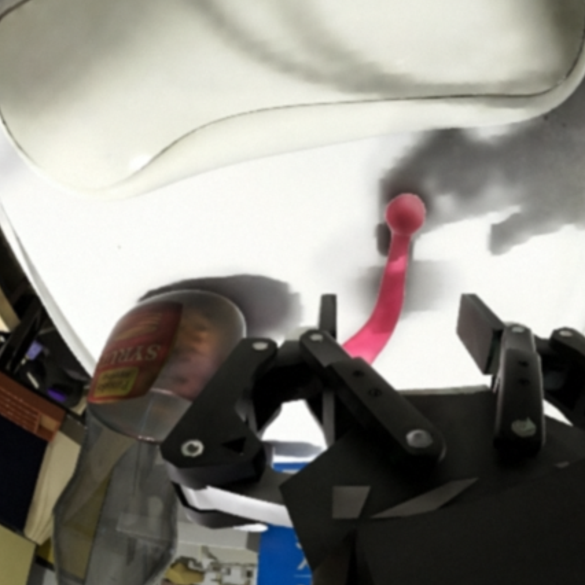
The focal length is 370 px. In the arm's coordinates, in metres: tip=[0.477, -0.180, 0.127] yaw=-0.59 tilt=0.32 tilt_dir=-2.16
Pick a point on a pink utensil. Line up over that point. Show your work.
Pink utensil: pixel (368, 341)
Where the gripper would land: (388, 263)
Offset right in the image: about -0.007 m
Offset up in the image: about -0.061 m
Image right, in the arm's axes = (cos(yaw), sin(yaw)) = (cos(-0.59), sin(-0.59)) = (0.831, -0.556)
Image up, in the arm's axes = (-sin(yaw), cos(yaw)) = (0.556, 0.831)
Move = offset right * image right + offset up * image up = -0.007 * (0.831, -0.556) + (-0.061) * (0.556, 0.831) = (-0.040, -0.047) m
Goal = tip + move = (0.477, -0.180) + (-0.040, -0.047) = (0.437, -0.227) m
Distance to move = sqrt((-0.040)^2 + (-0.047)^2) = 0.062 m
Lined up before the move (within 0.02 m)? 0.062 >= 0.02, so no
